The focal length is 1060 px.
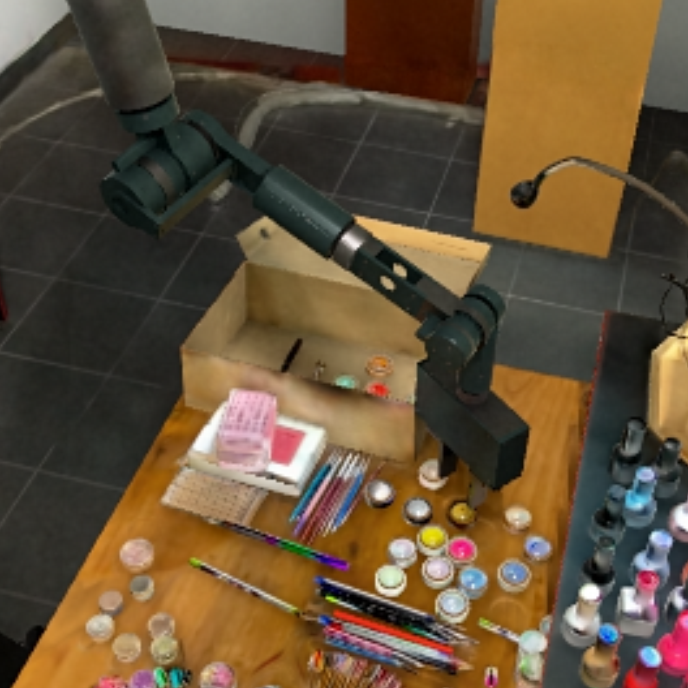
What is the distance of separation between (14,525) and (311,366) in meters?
1.073

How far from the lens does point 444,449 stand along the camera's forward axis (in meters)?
1.276

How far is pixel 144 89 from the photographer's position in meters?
1.005

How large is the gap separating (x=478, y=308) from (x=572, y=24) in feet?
5.651

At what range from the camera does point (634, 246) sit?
9.879 feet

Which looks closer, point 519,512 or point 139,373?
point 519,512

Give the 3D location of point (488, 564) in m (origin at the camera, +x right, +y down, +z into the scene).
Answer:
(0.175, 0.266, 1.277)

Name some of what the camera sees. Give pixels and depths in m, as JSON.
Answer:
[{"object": "pink drill bit box", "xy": [256, 428], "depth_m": 1.344}]

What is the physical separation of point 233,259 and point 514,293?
0.778m

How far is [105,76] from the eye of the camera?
0.999 metres

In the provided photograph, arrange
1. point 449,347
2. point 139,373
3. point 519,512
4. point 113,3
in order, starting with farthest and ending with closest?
point 139,373, point 519,512, point 449,347, point 113,3

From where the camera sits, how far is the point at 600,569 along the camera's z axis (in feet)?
3.376

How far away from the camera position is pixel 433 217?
10.196 feet

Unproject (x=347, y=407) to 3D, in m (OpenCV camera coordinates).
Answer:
(0.006, 0.081, 1.361)

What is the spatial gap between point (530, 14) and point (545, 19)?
0.041 m

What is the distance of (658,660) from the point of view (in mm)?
920

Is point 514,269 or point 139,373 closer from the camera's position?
point 139,373

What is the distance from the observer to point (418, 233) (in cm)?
162.2
